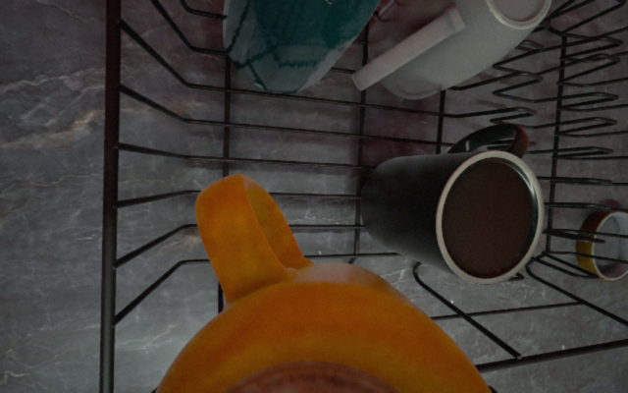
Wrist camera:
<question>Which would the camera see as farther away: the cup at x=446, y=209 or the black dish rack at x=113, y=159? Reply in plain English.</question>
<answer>The cup is more distant.</answer>
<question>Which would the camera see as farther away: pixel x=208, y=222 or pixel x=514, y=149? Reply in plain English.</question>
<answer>Pixel x=514, y=149 is more distant.</answer>
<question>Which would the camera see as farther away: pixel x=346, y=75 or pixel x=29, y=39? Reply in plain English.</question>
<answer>Pixel x=346, y=75 is more distant.</answer>
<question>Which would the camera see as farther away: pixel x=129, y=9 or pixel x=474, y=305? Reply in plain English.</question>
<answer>Pixel x=474, y=305 is more distant.</answer>
